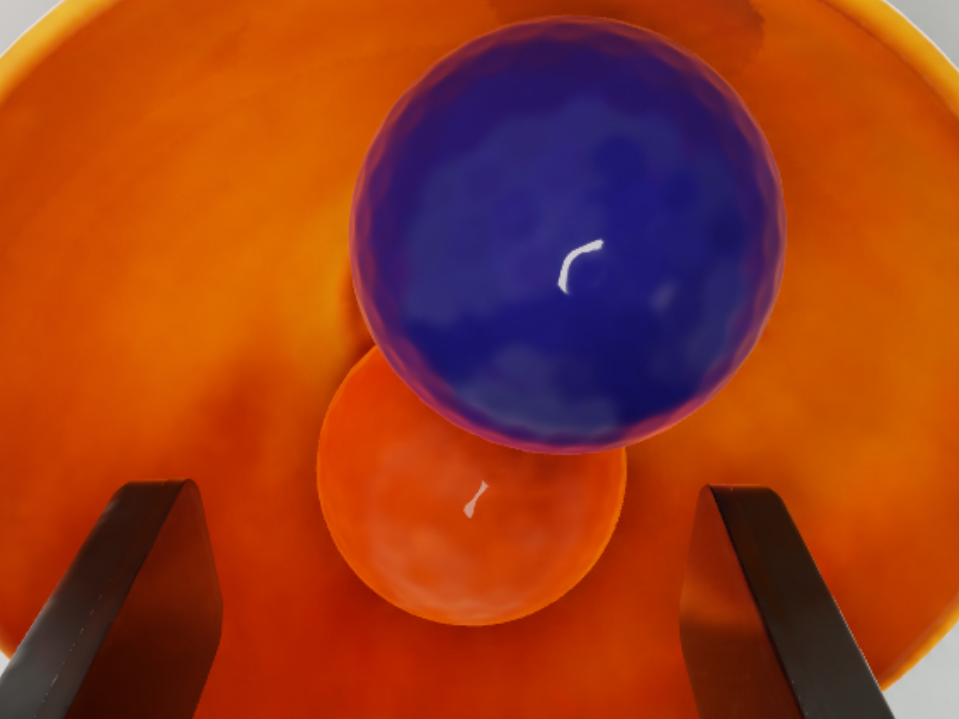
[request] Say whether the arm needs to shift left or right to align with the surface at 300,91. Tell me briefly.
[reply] The answer is left.
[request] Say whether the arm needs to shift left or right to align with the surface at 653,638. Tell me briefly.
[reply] The answer is right.
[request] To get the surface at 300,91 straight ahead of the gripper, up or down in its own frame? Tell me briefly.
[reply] Move the gripper up.
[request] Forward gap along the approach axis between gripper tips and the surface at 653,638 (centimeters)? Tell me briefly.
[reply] About 2 cm.
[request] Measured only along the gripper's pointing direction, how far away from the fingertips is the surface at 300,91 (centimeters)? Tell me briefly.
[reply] 3 cm more.
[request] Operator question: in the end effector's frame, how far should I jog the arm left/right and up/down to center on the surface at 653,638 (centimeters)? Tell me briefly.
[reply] You'd move 3 cm right and 4 cm down.
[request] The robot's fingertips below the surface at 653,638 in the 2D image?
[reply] No.
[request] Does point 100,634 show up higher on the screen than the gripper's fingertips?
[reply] No.
